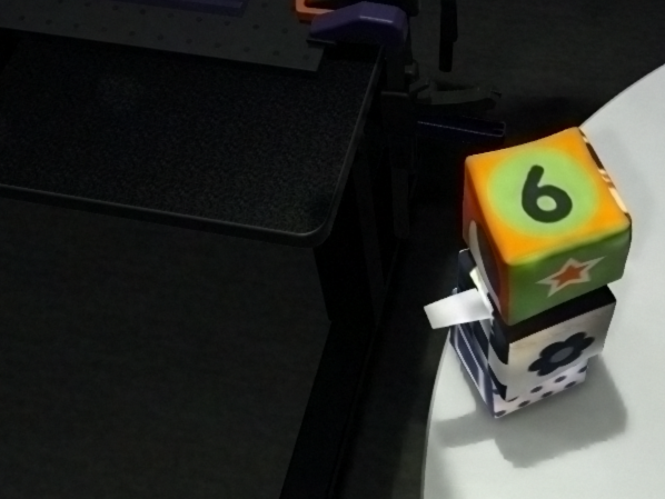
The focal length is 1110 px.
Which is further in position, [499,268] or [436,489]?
[436,489]

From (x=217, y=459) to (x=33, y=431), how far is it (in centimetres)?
28.0

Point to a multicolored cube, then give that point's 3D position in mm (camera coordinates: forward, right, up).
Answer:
(558,249), at (629, 129, 0)

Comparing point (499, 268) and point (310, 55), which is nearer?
point (499, 268)

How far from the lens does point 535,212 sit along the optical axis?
63.9 centimetres

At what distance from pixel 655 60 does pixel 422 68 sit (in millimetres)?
415

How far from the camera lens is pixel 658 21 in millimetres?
1976

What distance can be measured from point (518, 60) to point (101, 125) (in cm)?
119.8

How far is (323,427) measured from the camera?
150.5cm

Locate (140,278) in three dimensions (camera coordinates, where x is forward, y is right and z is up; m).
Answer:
(1.806, -0.304, -0.045)

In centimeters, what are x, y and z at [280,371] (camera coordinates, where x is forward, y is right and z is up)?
(168.9, -7.6, -18.2)

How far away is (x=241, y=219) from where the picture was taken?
2.773 ft

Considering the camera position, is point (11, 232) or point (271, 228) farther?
point (11, 232)

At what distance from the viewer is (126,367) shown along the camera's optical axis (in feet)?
5.655

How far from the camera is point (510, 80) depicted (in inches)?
76.37

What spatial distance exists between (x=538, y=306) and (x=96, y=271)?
1.253m

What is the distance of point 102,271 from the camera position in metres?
1.821

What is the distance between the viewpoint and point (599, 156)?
944mm
